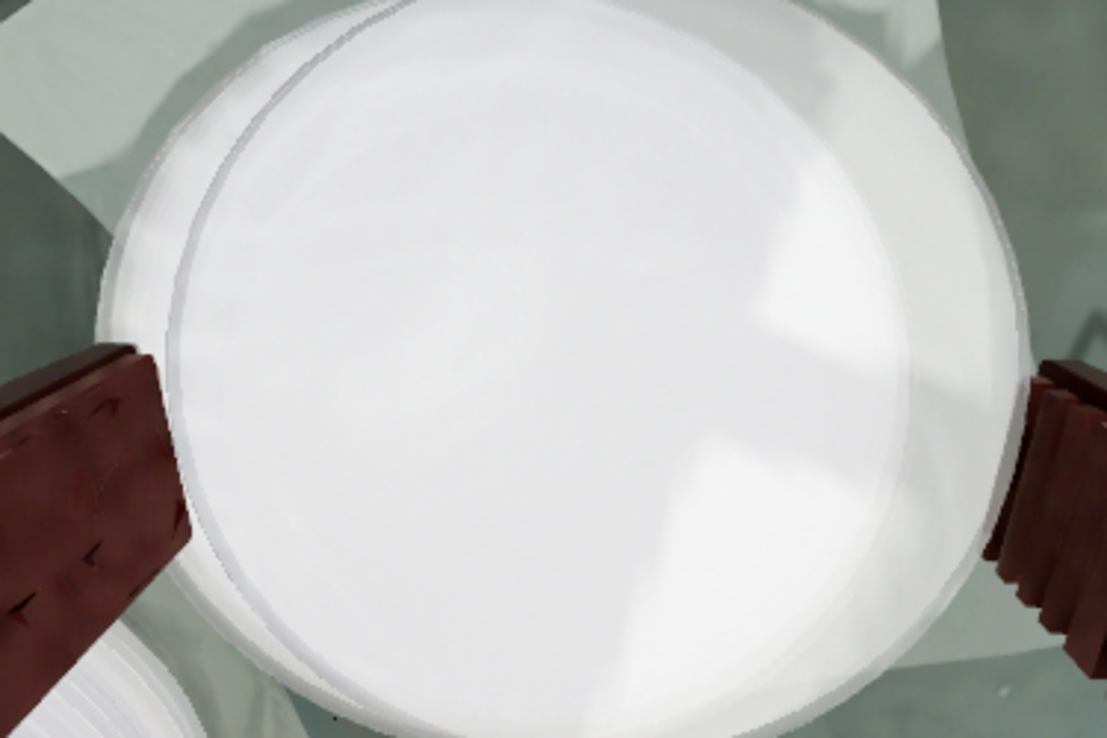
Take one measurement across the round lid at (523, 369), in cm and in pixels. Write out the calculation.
Actual size: about 8.1 cm
Endpoints: (166, 369), (1029, 369)
Apparent size = 1029 - 166 = 863 px
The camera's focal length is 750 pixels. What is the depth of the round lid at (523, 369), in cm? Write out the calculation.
Distance from the camera = focal length * actual size / apparent size = 750 * 8.1 / 863 = 7.0 cm
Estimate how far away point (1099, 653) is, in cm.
6.2
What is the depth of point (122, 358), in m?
0.072
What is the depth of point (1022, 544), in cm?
7.4
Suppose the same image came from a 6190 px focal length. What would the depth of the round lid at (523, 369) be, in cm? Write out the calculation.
Distance from the camera = focal length * actual size / apparent size = 6190 * 8.1 / 863 = 58.1 cm
